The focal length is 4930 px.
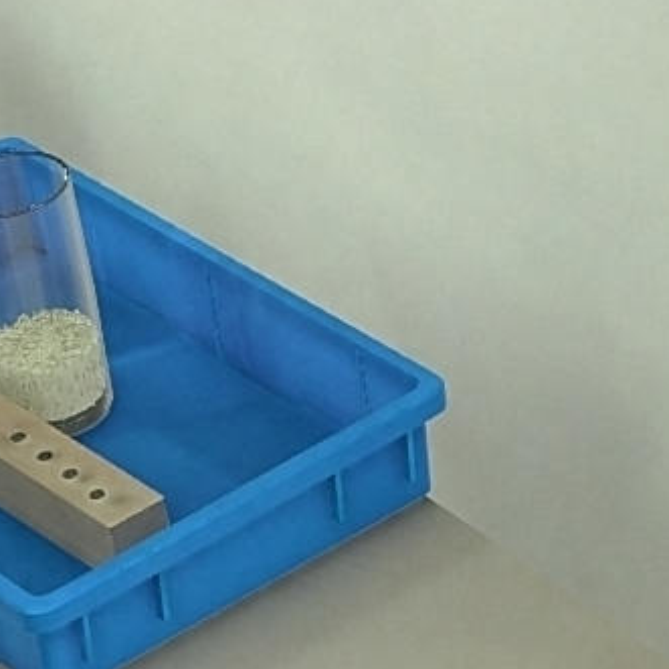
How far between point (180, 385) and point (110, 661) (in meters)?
0.232

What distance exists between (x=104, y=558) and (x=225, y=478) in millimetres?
92

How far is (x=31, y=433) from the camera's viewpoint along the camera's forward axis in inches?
91.29

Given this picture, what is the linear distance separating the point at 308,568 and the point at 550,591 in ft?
0.385

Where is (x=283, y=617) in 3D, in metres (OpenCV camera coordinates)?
(-0.023, 0.128, 2.232)

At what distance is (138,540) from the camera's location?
2256 millimetres

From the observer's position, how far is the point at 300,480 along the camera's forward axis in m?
2.221

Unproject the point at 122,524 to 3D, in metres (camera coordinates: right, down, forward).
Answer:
(-0.097, 0.087, 2.247)

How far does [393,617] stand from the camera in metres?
2.220

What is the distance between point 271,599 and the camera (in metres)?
2.246

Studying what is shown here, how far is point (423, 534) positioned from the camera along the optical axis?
2272 mm

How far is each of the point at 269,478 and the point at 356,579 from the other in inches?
2.76

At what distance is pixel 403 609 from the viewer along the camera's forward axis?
2.224m

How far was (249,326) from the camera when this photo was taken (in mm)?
2378
